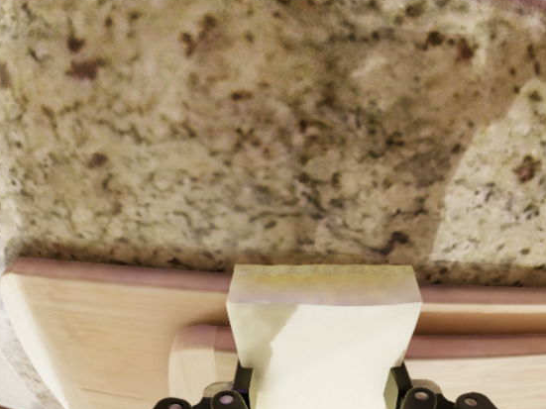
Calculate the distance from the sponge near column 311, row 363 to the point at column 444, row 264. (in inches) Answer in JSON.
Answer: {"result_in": 4.0}
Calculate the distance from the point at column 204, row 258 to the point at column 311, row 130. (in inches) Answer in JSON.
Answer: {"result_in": 3.6}
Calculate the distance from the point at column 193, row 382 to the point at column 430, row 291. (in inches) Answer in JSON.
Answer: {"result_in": 6.0}
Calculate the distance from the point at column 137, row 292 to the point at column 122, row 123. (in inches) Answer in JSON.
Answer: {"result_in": 3.7}
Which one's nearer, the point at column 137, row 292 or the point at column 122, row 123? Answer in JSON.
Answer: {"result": "point at column 122, row 123"}
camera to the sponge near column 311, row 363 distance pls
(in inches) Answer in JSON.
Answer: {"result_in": 5.9}
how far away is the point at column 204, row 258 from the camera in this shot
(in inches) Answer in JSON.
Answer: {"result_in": 8.3}
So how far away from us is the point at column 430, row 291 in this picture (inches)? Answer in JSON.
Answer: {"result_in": 8.1}
